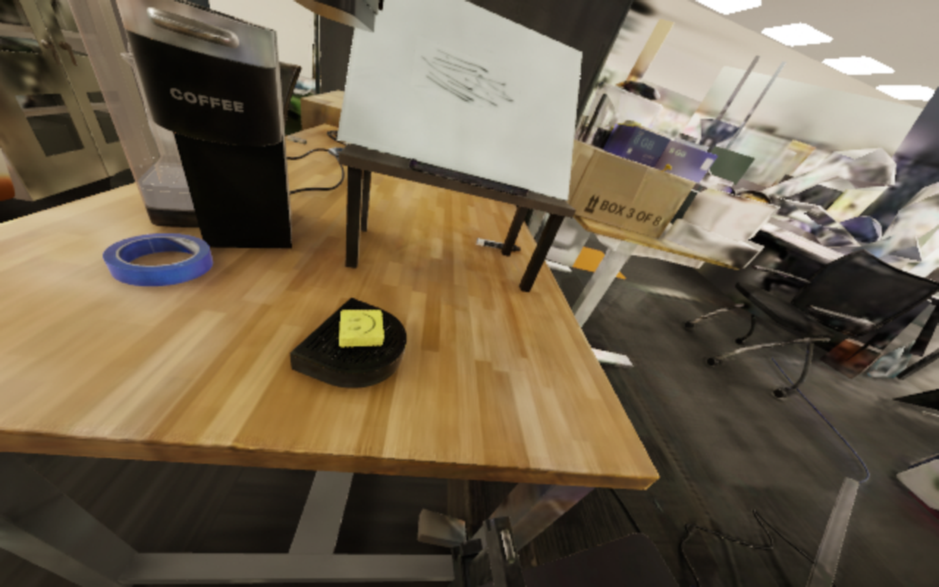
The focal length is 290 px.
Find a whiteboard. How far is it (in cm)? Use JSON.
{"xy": [411, 75], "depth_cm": 45.8}
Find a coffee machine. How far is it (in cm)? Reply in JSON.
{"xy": [207, 71], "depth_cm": 28.1}
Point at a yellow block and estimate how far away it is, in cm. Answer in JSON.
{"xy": [351, 338], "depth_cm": 33.5}
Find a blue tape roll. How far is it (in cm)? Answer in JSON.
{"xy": [125, 250], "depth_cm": 39.2}
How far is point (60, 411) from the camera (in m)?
0.250
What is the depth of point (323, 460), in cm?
28.4
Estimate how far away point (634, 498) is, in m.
1.093
